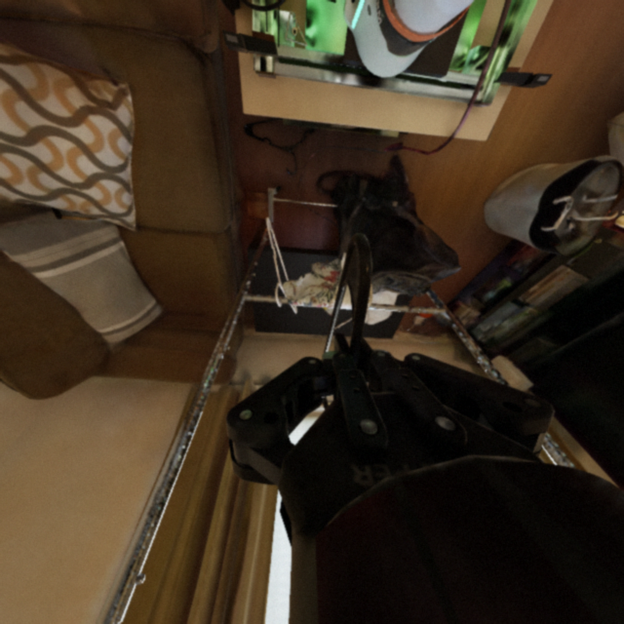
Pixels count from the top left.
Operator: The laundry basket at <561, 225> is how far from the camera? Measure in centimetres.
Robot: approx. 121.1cm
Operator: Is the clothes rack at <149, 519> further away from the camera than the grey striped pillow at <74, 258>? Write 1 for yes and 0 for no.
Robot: 0
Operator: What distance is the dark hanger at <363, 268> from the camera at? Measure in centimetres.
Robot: approx. 11.1cm
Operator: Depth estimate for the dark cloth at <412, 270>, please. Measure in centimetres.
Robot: approx. 78.5cm
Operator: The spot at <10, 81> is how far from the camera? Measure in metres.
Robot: approx. 0.515m
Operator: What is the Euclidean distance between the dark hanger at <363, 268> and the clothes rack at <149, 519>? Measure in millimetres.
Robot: approx. 416mm
